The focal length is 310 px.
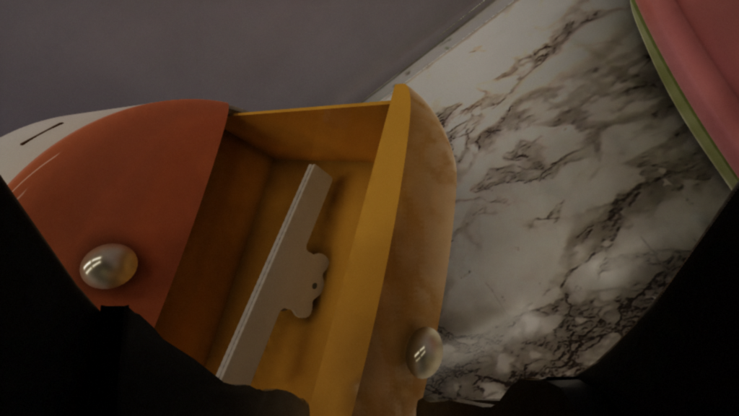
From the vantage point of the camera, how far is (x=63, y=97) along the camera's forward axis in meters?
0.302

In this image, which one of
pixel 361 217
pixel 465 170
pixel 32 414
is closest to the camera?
pixel 32 414

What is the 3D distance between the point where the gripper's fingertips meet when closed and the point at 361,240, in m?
0.055

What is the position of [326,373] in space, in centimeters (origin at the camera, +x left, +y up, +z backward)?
(1.6, -6.2, -11.4)

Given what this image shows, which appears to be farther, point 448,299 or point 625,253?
point 448,299

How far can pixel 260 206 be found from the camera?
0.899ft

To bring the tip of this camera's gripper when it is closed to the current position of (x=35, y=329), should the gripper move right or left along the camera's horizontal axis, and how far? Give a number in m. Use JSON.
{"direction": "left", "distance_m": 0.019}

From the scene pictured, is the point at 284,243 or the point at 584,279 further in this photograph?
the point at 584,279

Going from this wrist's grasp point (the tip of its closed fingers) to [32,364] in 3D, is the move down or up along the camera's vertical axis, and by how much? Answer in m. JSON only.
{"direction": "up", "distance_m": 0.042}

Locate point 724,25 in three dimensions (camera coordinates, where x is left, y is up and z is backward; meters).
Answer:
(-0.175, 0.090, -0.150)

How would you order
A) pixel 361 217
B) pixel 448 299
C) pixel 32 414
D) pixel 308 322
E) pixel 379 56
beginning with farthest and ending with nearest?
pixel 379 56, pixel 448 299, pixel 308 322, pixel 361 217, pixel 32 414

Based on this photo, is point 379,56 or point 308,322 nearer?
point 308,322

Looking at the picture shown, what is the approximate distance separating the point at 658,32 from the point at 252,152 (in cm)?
28.8

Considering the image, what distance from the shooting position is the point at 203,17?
286 millimetres

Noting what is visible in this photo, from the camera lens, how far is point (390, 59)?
1.273 feet

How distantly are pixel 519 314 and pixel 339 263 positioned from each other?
150 millimetres

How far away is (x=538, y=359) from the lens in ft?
0.751

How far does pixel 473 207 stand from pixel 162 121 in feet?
0.808

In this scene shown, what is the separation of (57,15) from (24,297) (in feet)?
1.215

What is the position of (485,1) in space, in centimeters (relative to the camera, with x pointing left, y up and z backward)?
(-14.0, 24.9, -36.9)

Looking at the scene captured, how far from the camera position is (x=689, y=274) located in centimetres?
1.9

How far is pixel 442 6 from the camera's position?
1.164ft

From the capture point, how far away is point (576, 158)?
0.257 m

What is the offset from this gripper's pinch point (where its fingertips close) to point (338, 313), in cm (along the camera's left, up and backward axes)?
(1.1, 1.0, -3.4)

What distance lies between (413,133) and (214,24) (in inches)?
10.72

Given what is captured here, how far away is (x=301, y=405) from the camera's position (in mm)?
77

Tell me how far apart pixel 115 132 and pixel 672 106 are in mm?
372
